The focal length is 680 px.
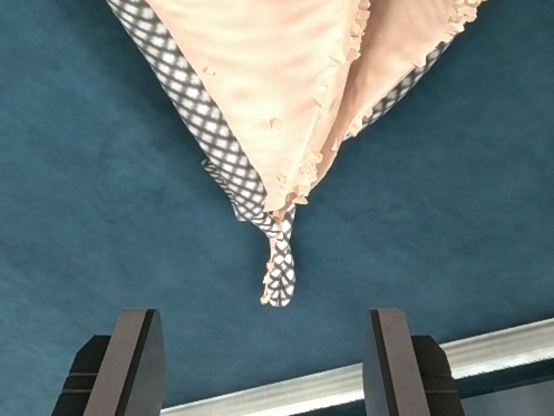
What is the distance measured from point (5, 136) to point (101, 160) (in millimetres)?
24

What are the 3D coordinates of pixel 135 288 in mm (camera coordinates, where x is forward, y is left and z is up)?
(213, 44, -25)

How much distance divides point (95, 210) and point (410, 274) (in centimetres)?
9.4

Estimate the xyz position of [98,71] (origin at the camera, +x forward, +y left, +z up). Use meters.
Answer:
(0.156, 0.041, 0.031)

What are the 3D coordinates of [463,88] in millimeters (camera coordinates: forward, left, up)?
(157, -43, 28)

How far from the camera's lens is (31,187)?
182mm

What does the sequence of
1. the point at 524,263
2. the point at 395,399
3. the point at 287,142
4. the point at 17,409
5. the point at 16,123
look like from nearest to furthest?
the point at 395,399 < the point at 287,142 < the point at 16,123 < the point at 524,263 < the point at 17,409

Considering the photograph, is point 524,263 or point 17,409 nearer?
point 524,263

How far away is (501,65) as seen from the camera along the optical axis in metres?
0.153

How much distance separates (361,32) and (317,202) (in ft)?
0.208

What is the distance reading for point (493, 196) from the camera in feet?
0.598

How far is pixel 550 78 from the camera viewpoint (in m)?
0.155

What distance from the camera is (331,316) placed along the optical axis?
0.222m

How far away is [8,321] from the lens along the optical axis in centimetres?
22.7

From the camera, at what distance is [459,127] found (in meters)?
0.166

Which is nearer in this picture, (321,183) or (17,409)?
(321,183)

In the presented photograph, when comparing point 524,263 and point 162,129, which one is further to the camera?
point 524,263

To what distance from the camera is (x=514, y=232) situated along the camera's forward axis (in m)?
0.192

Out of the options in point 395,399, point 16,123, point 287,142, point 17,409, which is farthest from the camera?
point 17,409

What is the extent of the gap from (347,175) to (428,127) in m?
0.025

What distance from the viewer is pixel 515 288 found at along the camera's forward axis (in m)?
0.210

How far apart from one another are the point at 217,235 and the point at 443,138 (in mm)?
69

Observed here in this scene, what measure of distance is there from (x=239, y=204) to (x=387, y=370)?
5.6 centimetres
